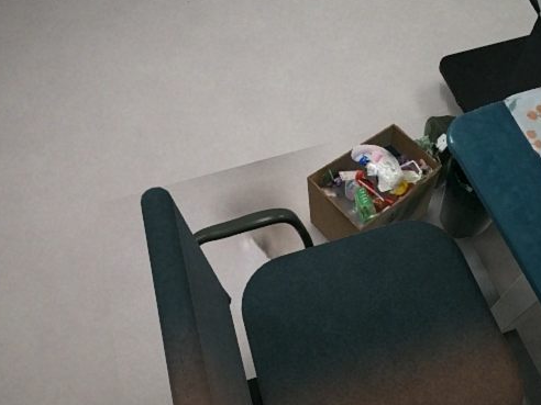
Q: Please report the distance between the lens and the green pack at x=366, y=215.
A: 1.42 m.
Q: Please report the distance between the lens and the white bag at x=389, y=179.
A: 1.46 m.
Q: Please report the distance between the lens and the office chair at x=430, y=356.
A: 1.08 m.
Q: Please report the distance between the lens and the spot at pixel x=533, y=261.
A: 0.88 m.
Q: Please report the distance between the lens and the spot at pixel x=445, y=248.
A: 1.22 m.
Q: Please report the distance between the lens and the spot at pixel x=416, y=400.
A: 1.05 m.
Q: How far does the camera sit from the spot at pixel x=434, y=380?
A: About 1.06 m from the camera.
